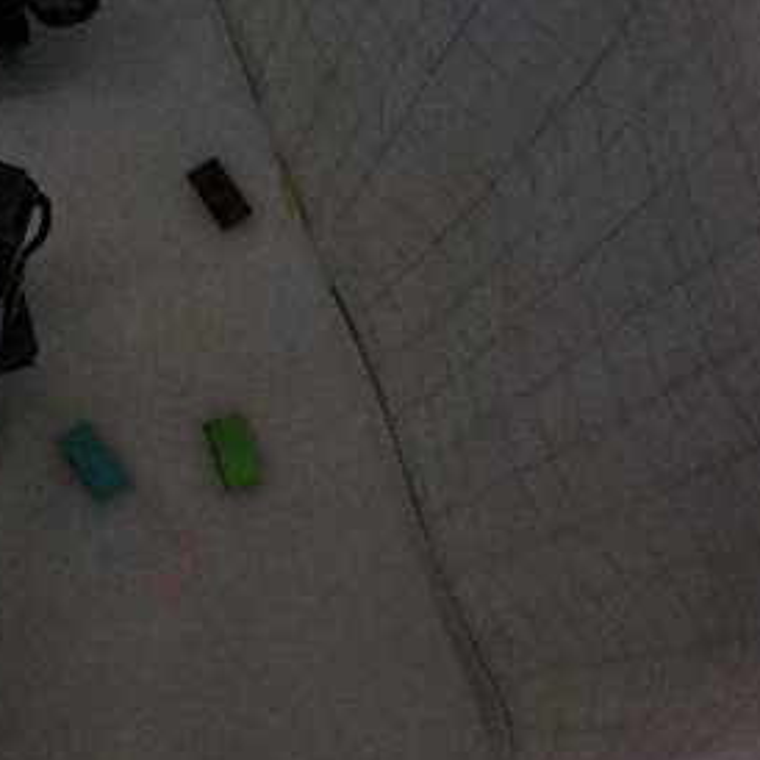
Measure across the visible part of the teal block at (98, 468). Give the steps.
True size: about 6.1 cm
Opposite edges: (71, 433), (114, 490)
Size in the image = sqrt((114 - 71)^2 + (490 - 433)^2) = 71 px
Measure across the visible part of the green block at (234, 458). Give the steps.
True size: about 6.3 cm
Opposite edges: (221, 417), (245, 488)
Size in the image = sqrt((245 - 221)^2 + (488 - 417)^2) = 75 px
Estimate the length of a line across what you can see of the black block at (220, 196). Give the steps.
True size: about 6.4 cm
Opposite edges: (201, 166), (239, 224)
Size in the image = sqrt((239 - 201)^2 + (224 - 166)^2) = 69 px
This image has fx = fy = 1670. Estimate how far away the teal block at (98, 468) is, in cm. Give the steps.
Depth = focal length * true size / size in the image = 1670 * 6.1 / 71 = 143.5 cm
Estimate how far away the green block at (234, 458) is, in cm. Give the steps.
Depth = focal length * true size / size in the image = 1670 * 6.3 / 75 = 140.3 cm
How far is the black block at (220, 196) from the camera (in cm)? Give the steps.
Depth = focal length * true size / size in the image = 1670 * 6.4 / 69 = 154.9 cm
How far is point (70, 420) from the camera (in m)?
1.440
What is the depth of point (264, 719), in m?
1.374
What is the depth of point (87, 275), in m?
1.485
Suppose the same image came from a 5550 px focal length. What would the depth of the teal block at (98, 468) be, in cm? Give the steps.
Depth = focal length * true size / size in the image = 5550 * 6.1 / 71 = 476.8 cm
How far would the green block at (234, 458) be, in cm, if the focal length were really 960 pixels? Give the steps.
Depth = focal length * true size / size in the image = 960 * 6.3 / 75 = 80.6 cm
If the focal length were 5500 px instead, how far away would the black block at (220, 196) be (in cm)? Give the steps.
Depth = focal length * true size / size in the image = 5500 * 6.4 / 69 = 510.1 cm
